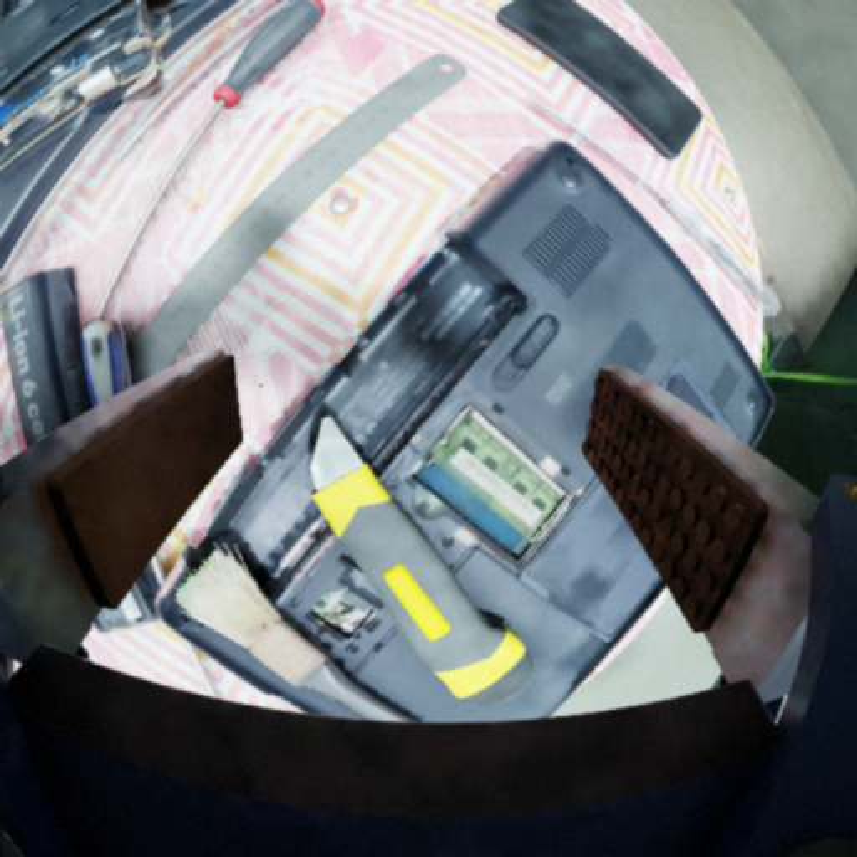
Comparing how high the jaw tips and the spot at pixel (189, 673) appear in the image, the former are higher.
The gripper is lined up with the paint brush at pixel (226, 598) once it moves 8.7 centimeters left and 10.8 centimeters down.
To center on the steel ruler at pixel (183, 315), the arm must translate left.
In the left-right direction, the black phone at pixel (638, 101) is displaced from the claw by 14.9 centimeters right.
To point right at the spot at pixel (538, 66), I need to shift 7.7 centimeters right and 16.5 centimeters up.
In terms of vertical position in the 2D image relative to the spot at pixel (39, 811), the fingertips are further up.
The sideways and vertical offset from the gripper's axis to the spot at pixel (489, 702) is 3.4 centimeters right and 17.2 centimeters down.
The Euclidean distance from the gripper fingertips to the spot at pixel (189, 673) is 24.4 centimeters.
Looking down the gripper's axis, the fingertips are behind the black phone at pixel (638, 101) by 19.4 centimeters.
